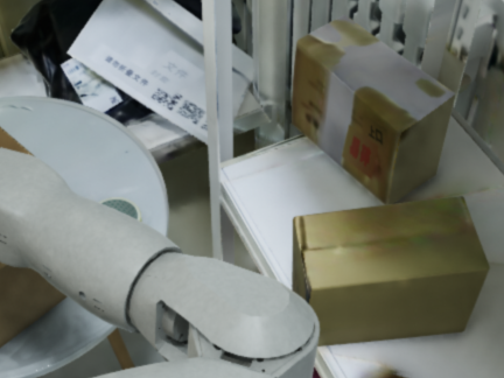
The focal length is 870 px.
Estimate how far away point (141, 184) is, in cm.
151.9
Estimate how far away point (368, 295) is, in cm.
95.1
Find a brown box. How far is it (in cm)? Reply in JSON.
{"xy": [376, 254], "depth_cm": 95.1}
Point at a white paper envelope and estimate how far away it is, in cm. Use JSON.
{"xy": [139, 49], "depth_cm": 181.6}
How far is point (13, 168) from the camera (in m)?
0.957
